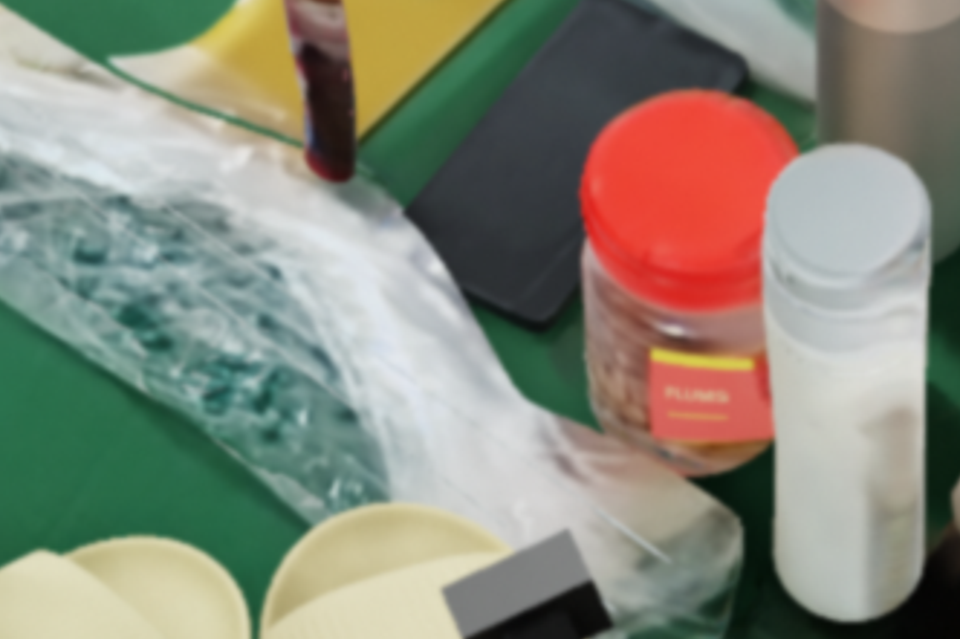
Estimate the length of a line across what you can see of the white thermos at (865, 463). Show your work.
Physical size ≈ 5.5 cm
Opposite edges: (775, 462), (921, 464)
Size in pixels = √((921 − 775)² + (464 − 462)²) = 146 px
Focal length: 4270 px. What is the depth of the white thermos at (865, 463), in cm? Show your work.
Distance from the camera = focal length × physical size / size in pixels = 4270 × 5.5 / 146 = 160.9 cm
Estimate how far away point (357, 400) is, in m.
1.66
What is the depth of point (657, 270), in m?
1.56
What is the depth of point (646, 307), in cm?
159.1
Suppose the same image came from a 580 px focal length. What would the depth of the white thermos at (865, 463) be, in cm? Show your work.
Distance from the camera = focal length × physical size / size in pixels = 580 × 5.5 / 146 = 21.8 cm
